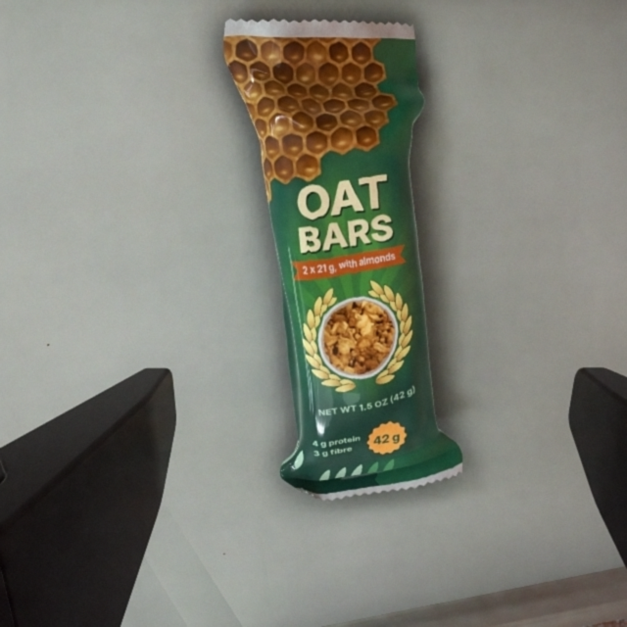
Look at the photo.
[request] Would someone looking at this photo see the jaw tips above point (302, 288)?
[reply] no
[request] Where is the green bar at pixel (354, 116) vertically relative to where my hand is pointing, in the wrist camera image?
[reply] up by 3.3 centimeters
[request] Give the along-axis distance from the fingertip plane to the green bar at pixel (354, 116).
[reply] approximately 9.4 centimeters
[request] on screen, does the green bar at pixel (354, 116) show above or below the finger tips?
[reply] above
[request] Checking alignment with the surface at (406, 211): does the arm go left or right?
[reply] right
